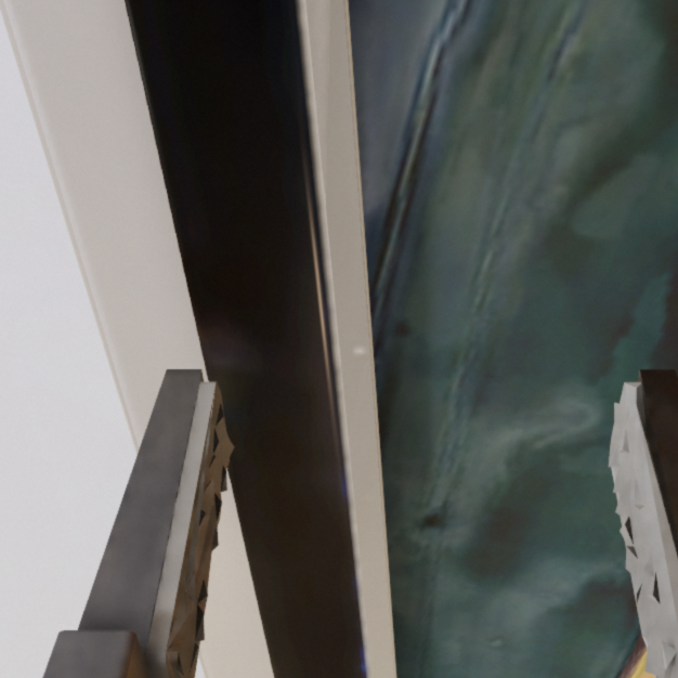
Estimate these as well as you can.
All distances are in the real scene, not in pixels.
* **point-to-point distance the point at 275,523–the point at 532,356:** 7.2 centimetres
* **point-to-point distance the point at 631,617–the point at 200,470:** 21.5 centimetres
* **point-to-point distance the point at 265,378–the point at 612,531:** 11.2 centimetres
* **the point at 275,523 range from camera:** 25.0 centimetres
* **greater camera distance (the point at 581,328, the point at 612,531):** the point at 612,531
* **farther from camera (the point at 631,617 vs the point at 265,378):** the point at 631,617
